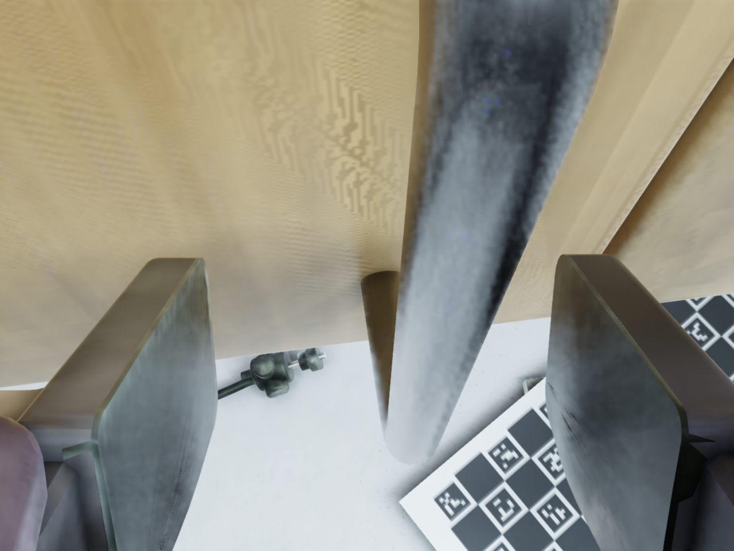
The Euclidean distance from the black cable @ (261, 372) to the spot at pixel (593, 191) measures 54 cm.
The black cable @ (261, 372) lies at roughly 63 cm from the camera.
Relative to the camera, the spot at pixel (729, 43) sits at a depth of 8 cm.
Taking depth into account, the spot at pixel (623, 264) and the spot at pixel (729, 43) are 3 cm apart.
Measured from the camera, the spot at pixel (623, 264) is 8 cm away.
From where the picture was taken, the spot at pixel (692, 238) is about 13 cm away.
